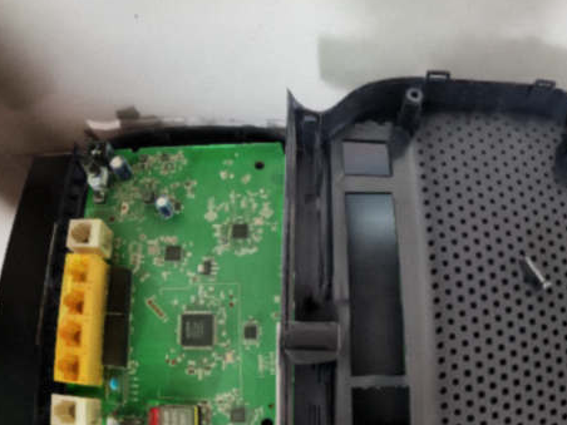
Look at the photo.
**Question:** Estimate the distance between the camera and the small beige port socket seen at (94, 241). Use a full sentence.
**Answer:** The small beige port socket seen at (94, 241) sits about 7.2 in away.

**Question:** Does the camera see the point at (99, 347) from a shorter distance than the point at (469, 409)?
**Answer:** nope

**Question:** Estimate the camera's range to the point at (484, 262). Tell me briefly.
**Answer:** Around 5.2 in.

